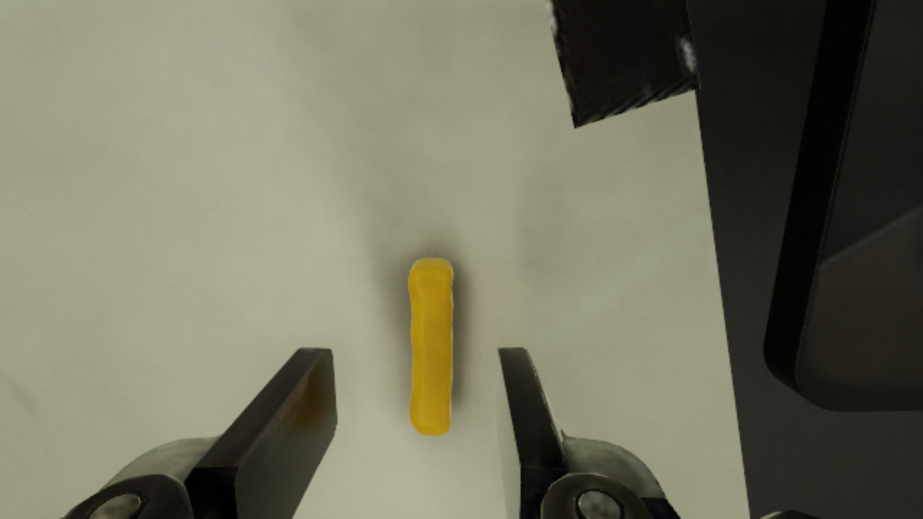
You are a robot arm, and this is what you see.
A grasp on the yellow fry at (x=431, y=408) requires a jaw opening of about 11 millimetres.
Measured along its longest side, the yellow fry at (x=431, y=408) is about 53 millimetres.
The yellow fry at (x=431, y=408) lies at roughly 110 millimetres from the camera.
